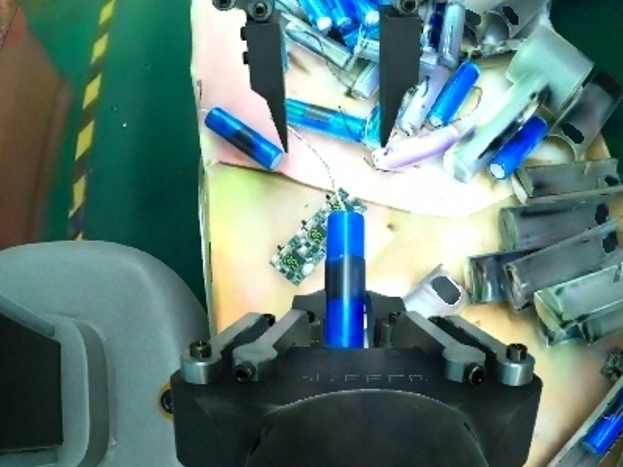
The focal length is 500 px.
3D distance between the blue battery near (350, 289) and the green circuit board strip near (306, 241) ... 0.13 m
3D distance between pixel (328, 431) and pixel (470, 55) ... 0.37 m
3D distance between pixel (272, 67) and pixel (570, 466) ... 0.31 m
3D distance between pixel (473, 57) and pixel (505, 235) ... 0.15 m
extra depth of pixel (473, 57) over pixel (272, 67) ... 0.19 m
distance camera to the green circuit board strip near (306, 241) ... 0.34 m
depth margin pixel (570, 466) over the blue battery near (350, 289) ... 0.06 m
